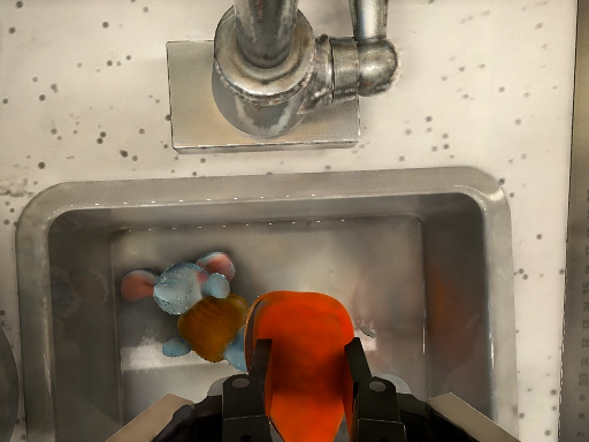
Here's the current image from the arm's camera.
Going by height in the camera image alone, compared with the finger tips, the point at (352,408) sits lower.
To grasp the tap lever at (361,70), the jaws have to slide right.
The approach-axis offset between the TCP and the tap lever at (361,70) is 2.4 centimetres.
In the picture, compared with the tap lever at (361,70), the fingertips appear lower.
